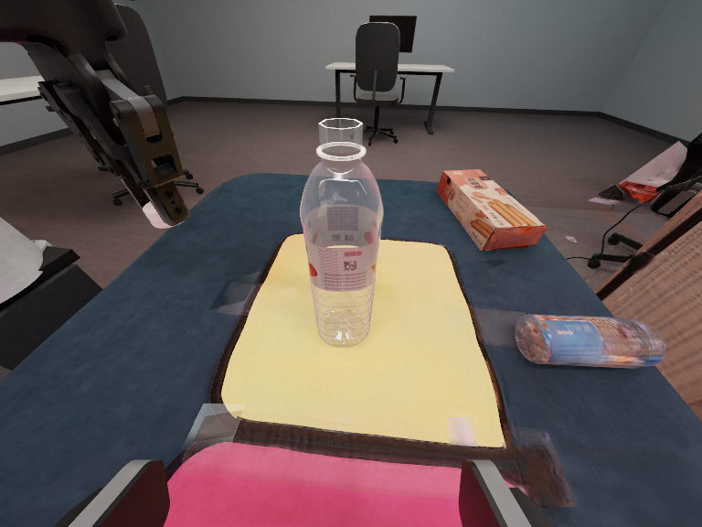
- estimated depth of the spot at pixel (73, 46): 13 centimeters
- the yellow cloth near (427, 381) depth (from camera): 25 centimeters
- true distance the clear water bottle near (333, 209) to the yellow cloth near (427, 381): 21 centimeters
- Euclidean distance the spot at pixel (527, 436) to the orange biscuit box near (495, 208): 34 centimeters
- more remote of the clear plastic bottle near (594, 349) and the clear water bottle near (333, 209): The clear plastic bottle
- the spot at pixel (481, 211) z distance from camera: 41 centimeters
